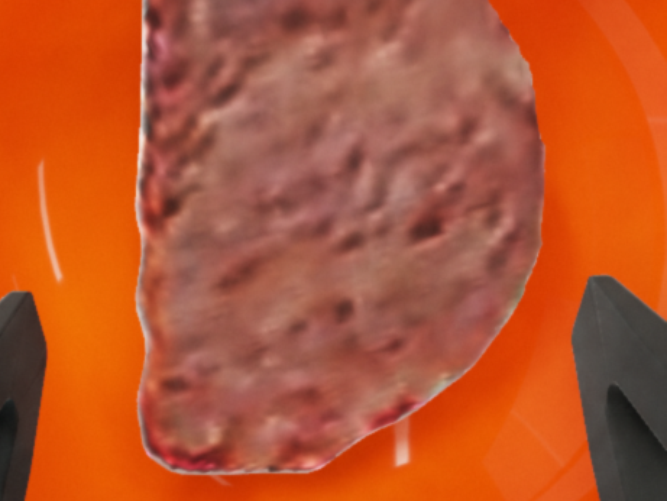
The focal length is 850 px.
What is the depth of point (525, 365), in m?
0.167
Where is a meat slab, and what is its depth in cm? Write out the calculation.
Position in the image: (301, 29)
Endpoints: (139, 138), (533, 90)
Span in the image = sqrt((533 - 139)^2 + (138 - 90)^2) = 397 px
True span ≈ 5.9 cm
Depth = focal length * true span / span in the image = 850 * 5.9 / 397 = 12.6 cm
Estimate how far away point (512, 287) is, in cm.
14.2
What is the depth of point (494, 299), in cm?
14.2
